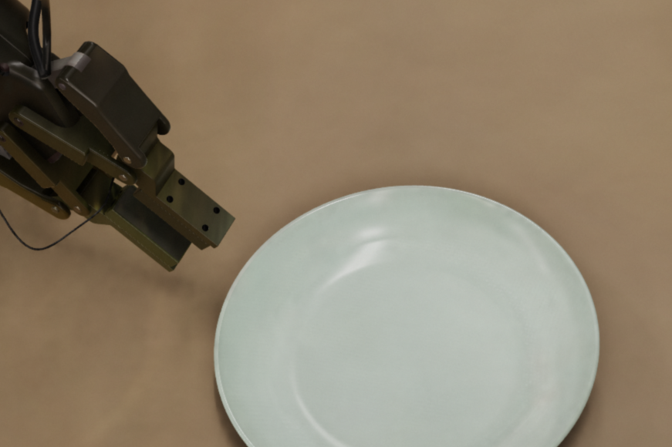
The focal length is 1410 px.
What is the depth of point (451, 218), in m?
0.78
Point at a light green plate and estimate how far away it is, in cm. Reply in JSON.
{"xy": [450, 402], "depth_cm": 72.6}
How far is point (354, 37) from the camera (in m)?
0.89
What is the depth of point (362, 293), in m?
0.77
